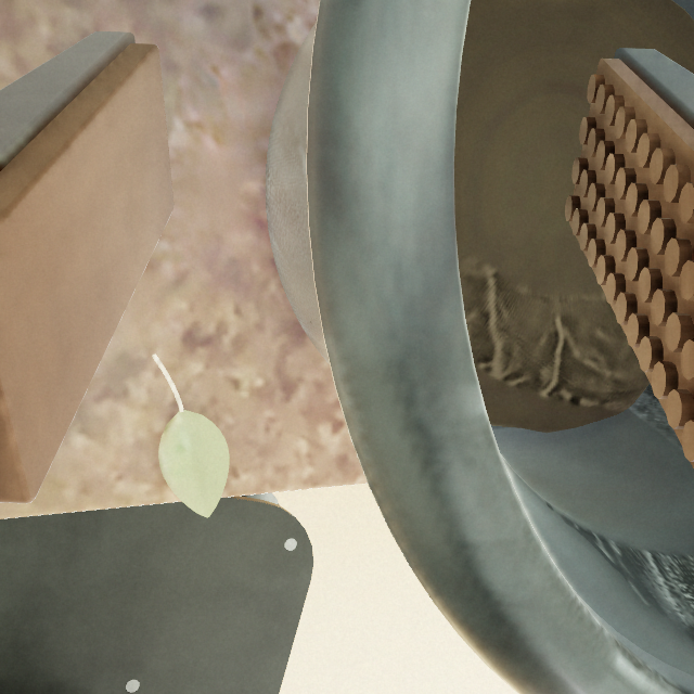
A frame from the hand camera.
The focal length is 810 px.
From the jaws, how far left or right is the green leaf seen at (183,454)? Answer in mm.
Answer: Should be 48 millimetres to the left.
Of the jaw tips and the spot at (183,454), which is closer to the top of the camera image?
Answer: The jaw tips are nearer the top of the camera image than the spot at (183,454).
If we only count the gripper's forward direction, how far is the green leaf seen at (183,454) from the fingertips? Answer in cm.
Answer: About 7.0 centimetres, forward only.
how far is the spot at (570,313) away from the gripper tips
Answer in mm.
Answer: Roughly 144 millimetres.
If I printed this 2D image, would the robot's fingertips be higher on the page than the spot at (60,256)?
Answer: Yes.
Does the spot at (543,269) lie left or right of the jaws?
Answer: From what I can see, right.
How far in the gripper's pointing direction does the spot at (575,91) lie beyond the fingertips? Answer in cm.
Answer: Roughly 12.4 centimetres ahead of the tips.
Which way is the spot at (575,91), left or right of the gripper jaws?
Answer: I'm going with right.
